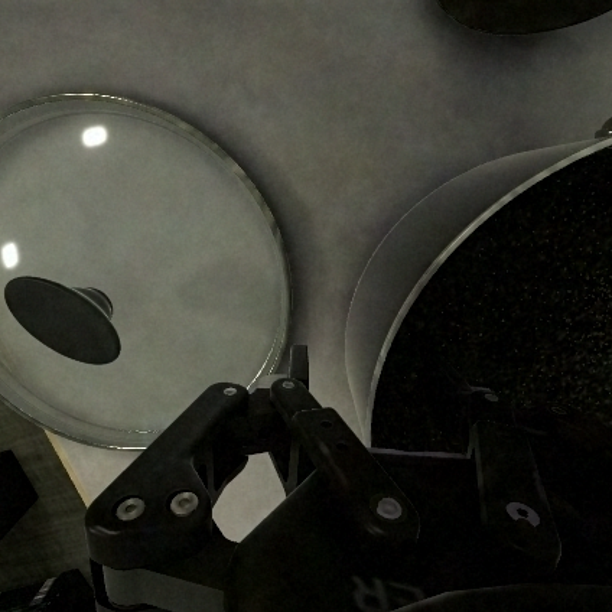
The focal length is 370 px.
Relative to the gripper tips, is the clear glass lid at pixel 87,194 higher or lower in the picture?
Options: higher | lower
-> higher
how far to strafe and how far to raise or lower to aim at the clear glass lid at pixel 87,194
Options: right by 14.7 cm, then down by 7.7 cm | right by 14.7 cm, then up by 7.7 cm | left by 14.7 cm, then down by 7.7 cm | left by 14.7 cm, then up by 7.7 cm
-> left by 14.7 cm, then up by 7.7 cm
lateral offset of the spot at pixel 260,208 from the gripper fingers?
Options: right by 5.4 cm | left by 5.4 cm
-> left by 5.4 cm
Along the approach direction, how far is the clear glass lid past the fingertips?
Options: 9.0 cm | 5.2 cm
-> 5.2 cm
